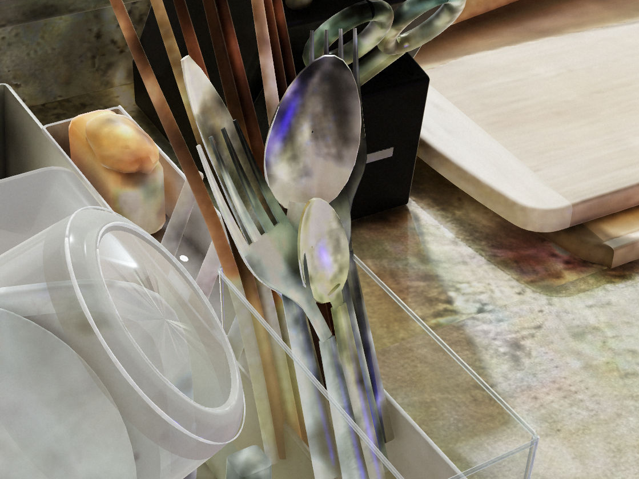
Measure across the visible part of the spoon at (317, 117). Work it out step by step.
True size ≈ 6.8 cm
Opposite edges: (292, 226), (333, 54)
Size in the image = √((333 − 292)² + (226 − 54)²) = 177 px
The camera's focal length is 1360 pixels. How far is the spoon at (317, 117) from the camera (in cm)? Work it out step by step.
Distance = focal length × true size / size in the image = 1360 × 6.8 / 177 = 52.2 cm
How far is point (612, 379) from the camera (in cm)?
74.9
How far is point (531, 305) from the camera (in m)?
0.801
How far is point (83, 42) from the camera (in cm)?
95.4
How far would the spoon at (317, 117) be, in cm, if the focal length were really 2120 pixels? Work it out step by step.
Distance = focal length × true size / size in the image = 2120 × 6.8 / 177 = 81.4 cm
